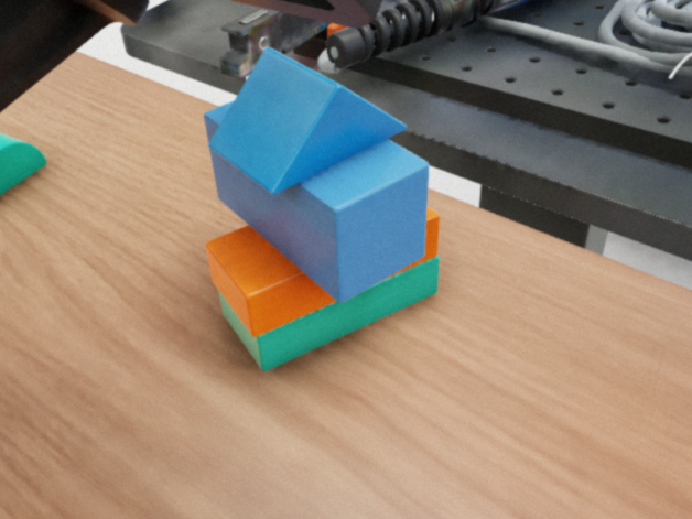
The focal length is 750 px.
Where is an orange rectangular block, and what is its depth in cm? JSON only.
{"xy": [249, 277], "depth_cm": 19.5}
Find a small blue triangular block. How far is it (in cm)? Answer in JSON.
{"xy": [274, 106], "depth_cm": 17.5}
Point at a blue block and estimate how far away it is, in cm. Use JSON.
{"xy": [337, 223], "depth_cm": 16.7}
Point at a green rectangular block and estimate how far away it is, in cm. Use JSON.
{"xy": [283, 337], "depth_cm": 20.5}
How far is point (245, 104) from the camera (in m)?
0.18
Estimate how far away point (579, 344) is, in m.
0.21
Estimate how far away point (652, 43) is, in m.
0.37
